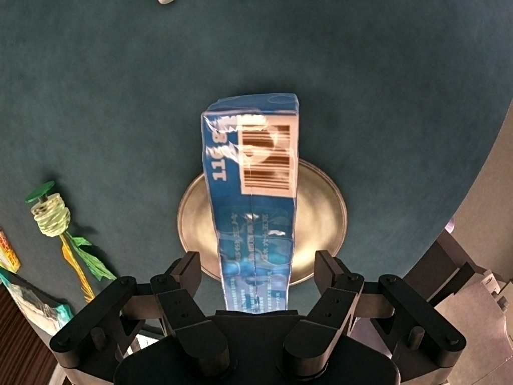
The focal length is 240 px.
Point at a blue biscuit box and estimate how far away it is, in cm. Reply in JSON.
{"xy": [252, 129], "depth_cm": 9.8}
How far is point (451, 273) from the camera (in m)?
0.251
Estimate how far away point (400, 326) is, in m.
0.071
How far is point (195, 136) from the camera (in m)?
0.162
